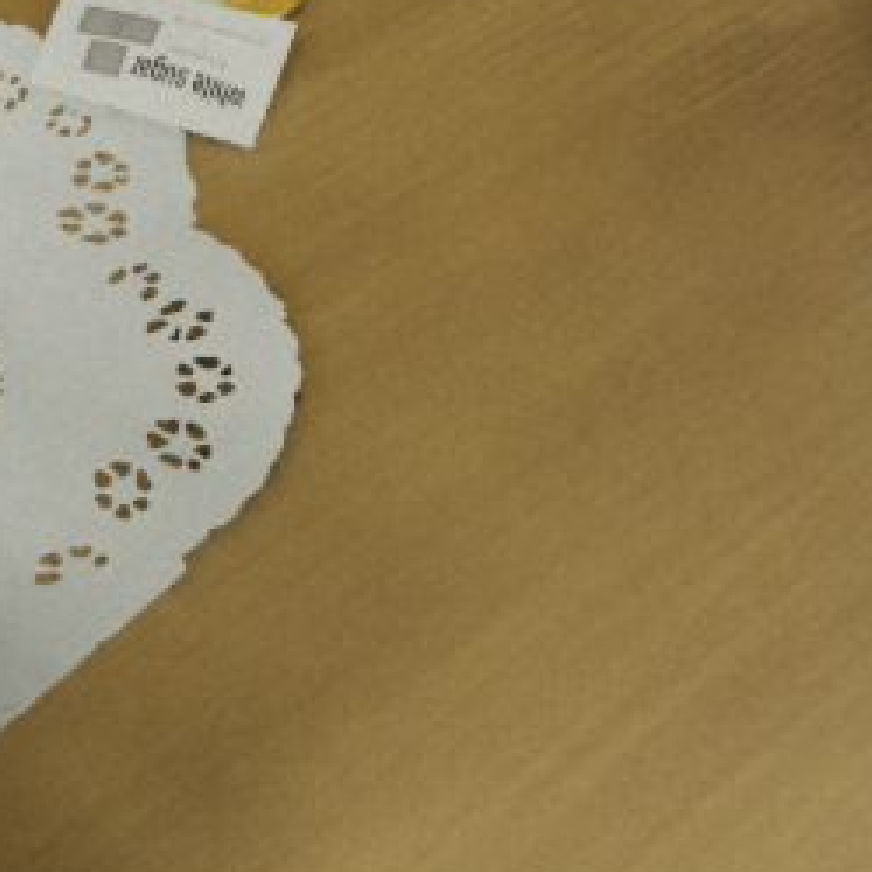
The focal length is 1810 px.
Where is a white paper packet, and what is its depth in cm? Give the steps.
Pixel: (173, 57)
Edges: (53, 22), (276, 86)
Size in pixels = sqrt((276 - 53)**2 + (86 - 22)**2) = 232 px
Actual size ~ 5.5 cm
Depth = focal length * actual size / size in pixels = 1810 * 5.5 / 232 = 42.9 cm
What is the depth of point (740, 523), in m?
0.398
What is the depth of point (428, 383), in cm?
40.3
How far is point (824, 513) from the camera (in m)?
0.403
